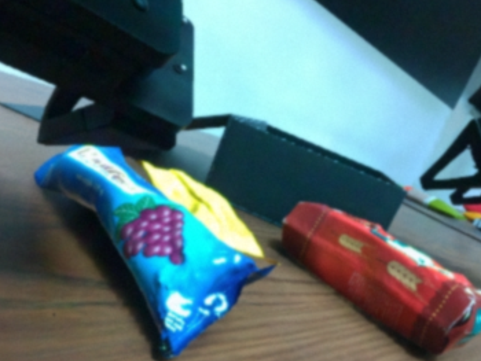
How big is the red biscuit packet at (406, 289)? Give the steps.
Real size: about 14.9 cm
Edges: (286, 217), (478, 332)
Size in the image = sqrt((478 - 286)^2 + (332 - 217)^2) = 224 px
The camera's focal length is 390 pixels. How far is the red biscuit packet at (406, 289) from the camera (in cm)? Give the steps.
Distance from the camera = focal length * real size / size in the image = 390 * 14.9 / 224 = 25.9 cm
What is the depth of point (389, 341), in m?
0.242
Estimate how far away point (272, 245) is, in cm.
32.7
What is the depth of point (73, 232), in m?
0.215
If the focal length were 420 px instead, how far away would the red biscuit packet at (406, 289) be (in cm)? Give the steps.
Distance from the camera = focal length * real size / size in the image = 420 * 14.9 / 224 = 27.9 cm
